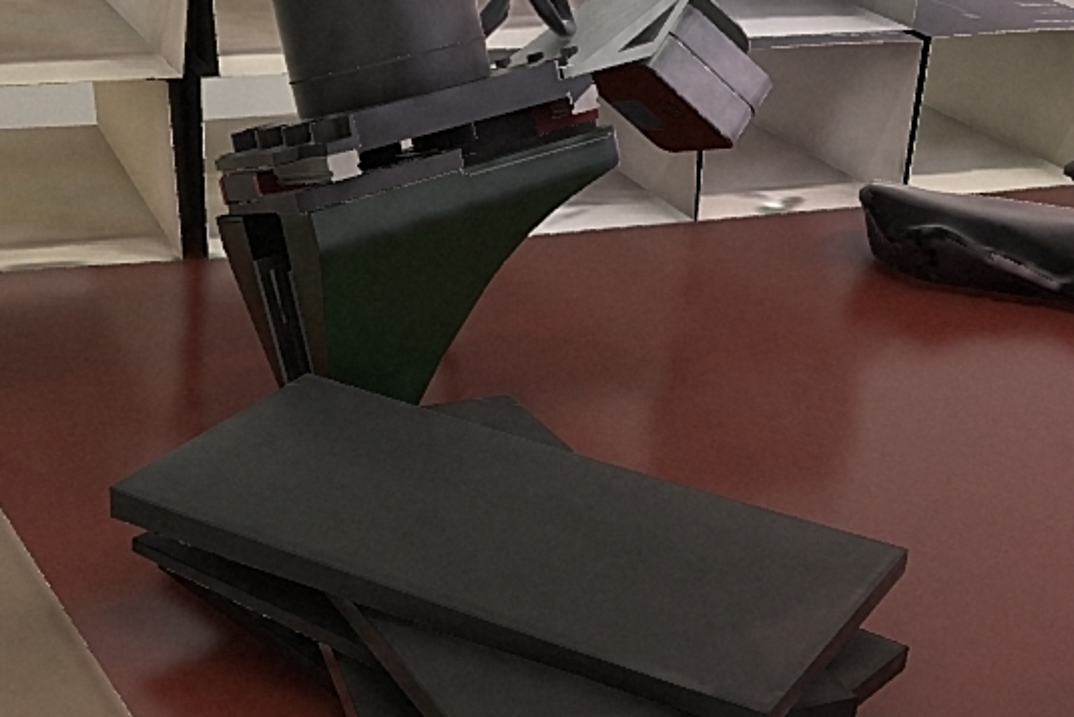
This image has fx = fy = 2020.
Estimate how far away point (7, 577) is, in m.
0.536
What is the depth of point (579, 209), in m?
0.848
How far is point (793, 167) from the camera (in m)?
0.915
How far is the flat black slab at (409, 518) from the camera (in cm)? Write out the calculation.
True size ≈ 17.3 cm
Edges: (174, 449), (842, 645)
Size in the image = √((842 - 174)² + (645 - 449)²) = 696 px
Distance = focal length × true size / size in the image = 2020 × 17.3 / 696 = 50.2 cm
